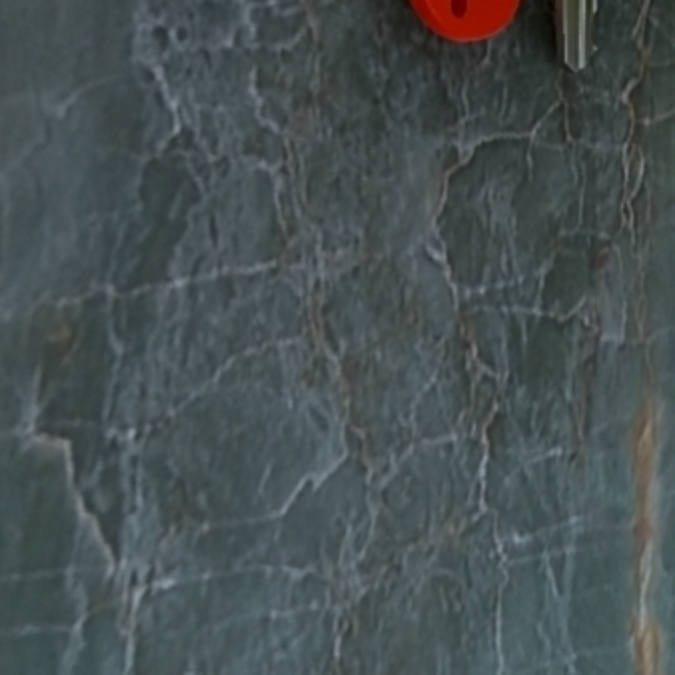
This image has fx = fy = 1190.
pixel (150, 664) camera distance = 14.6 cm
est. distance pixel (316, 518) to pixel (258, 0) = 6.6 cm
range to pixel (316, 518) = 15.6 cm
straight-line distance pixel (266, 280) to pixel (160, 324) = 1.5 cm
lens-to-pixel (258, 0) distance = 14.8 cm
